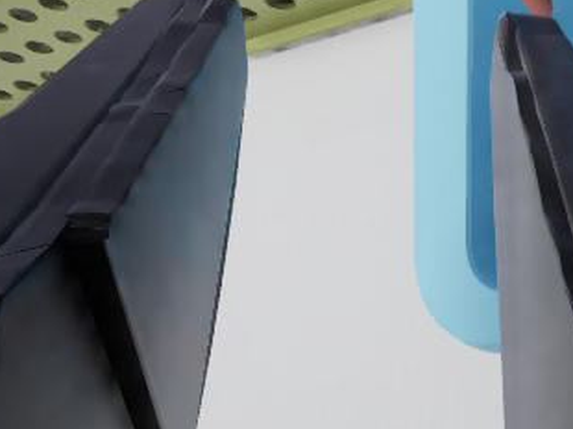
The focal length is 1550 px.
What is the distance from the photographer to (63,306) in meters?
0.095

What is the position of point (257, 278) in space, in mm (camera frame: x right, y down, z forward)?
(-7, 17, 412)

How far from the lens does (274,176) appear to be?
41.8cm

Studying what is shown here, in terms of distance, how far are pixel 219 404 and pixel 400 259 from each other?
6.9 centimetres

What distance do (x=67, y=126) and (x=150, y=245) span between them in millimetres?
10

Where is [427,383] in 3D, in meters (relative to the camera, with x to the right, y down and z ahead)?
(0.032, 0.039, 0.357)

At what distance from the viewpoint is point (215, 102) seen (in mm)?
135

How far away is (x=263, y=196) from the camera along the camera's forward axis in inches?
16.50

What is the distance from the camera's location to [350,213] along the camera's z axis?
0.392 meters

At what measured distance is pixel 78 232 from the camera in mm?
95

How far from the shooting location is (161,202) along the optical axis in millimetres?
112

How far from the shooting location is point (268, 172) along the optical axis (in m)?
0.420

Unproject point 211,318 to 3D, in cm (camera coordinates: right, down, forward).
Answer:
(-0.7, 1.0, 14.5)

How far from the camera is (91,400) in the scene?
0.106m
